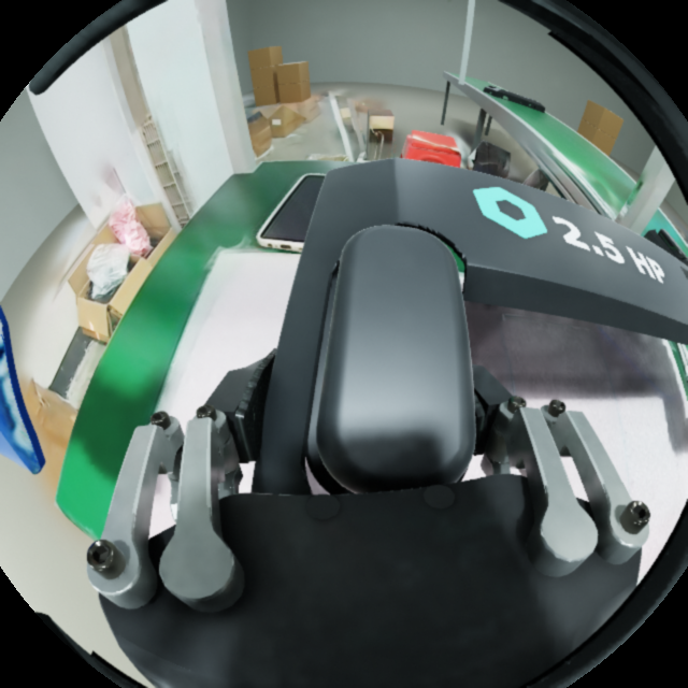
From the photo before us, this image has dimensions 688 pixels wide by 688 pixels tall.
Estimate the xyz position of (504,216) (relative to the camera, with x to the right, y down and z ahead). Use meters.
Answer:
(0.077, -0.061, 0.111)

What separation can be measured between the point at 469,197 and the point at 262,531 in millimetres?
150

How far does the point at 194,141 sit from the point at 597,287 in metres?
0.57

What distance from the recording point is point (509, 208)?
116 mm

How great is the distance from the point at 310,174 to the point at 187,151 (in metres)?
0.25

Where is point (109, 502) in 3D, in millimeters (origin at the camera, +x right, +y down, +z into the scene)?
(-211, 142, 162)

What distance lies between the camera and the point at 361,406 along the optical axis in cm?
6.7

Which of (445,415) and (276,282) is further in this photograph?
(276,282)

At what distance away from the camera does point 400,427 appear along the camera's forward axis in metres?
0.07

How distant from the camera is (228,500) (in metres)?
0.04

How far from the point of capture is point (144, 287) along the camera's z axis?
0.934 feet

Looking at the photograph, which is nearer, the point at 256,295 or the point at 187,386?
the point at 187,386

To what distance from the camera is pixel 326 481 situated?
79 millimetres

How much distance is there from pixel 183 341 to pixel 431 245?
240 mm

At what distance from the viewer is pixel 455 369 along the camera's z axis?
7.2 centimetres

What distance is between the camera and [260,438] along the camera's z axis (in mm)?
87
